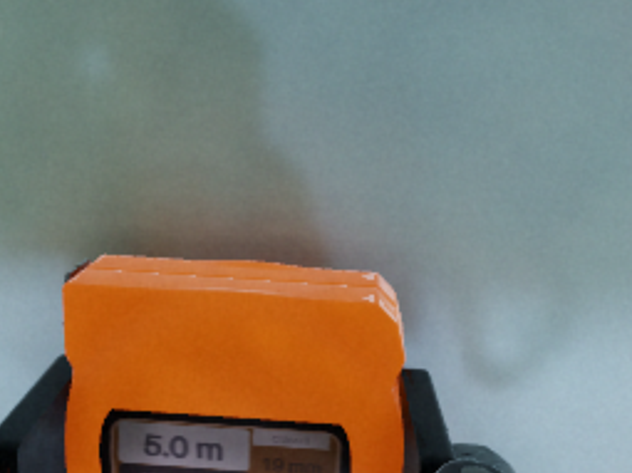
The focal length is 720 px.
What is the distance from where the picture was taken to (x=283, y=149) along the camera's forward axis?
0.165 m

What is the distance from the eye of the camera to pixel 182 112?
0.163 metres

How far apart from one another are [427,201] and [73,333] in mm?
82

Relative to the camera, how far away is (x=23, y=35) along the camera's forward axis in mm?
159

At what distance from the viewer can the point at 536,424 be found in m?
0.184

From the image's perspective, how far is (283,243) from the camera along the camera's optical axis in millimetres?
172

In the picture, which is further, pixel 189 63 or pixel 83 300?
pixel 189 63

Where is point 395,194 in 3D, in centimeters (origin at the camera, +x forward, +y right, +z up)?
(16.8, 1.9, 1.0)

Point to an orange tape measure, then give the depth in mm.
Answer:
(283,437), 135 mm

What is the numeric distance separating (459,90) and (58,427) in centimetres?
10.8

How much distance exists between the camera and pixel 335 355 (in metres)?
0.131

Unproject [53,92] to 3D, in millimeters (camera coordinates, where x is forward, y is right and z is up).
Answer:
(163, -57, 32)

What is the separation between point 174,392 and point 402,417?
4.4cm

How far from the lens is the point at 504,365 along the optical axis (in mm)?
180

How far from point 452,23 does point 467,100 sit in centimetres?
1.7

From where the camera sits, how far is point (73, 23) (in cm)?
15.9
